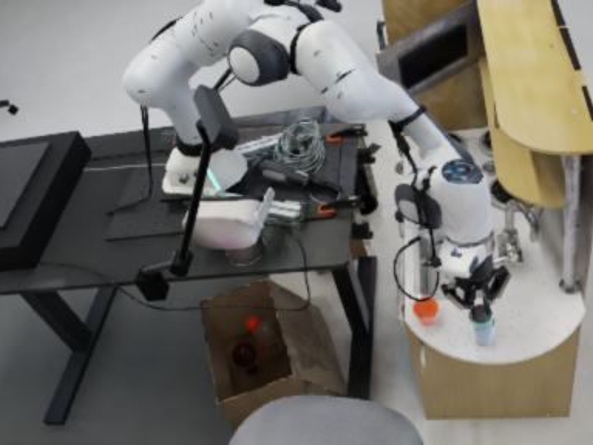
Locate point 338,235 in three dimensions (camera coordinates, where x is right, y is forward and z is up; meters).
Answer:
(0.097, 1.462, -0.030)

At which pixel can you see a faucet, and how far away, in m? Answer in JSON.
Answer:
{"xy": [510, 212], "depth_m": 1.380}

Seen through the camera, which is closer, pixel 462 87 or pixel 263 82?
pixel 263 82

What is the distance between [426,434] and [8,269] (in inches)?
47.96

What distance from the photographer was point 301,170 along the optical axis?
161.8 cm

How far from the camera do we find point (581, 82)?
47.31 inches

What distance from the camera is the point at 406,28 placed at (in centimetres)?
162.3

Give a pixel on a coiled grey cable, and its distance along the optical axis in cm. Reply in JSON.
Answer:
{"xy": [315, 133], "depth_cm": 165.3}

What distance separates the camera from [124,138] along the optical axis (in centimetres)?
196.6

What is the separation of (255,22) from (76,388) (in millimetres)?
1547

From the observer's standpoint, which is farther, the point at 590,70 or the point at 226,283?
the point at 590,70

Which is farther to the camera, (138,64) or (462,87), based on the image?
(462,87)

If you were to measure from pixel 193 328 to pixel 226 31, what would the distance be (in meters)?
1.341

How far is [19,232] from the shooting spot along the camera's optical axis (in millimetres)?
1624

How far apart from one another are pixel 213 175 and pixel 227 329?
2.583ft

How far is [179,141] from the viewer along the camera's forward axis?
1544 mm

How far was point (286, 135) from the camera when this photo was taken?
1664mm

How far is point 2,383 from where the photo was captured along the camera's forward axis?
7.658ft

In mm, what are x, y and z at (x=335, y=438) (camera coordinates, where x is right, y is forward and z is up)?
(85, 1375, -464)

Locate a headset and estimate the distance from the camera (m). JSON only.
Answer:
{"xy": [247, 220], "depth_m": 1.360}
